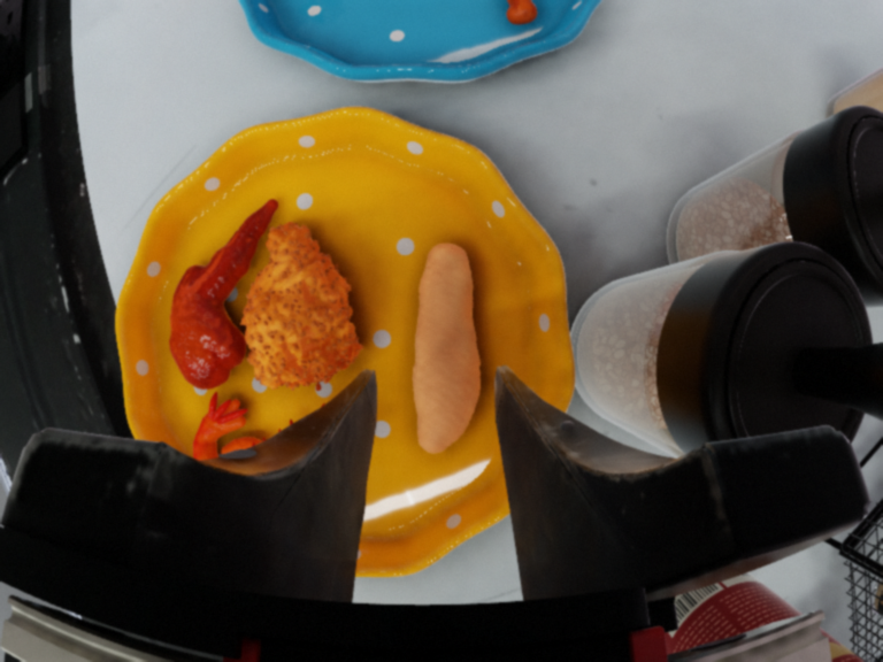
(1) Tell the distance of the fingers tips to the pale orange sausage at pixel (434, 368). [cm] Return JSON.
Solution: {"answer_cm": 2.8}
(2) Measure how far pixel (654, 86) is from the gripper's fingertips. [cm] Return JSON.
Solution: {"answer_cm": 17.9}
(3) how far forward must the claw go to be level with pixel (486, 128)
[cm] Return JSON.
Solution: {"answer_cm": 10.8}
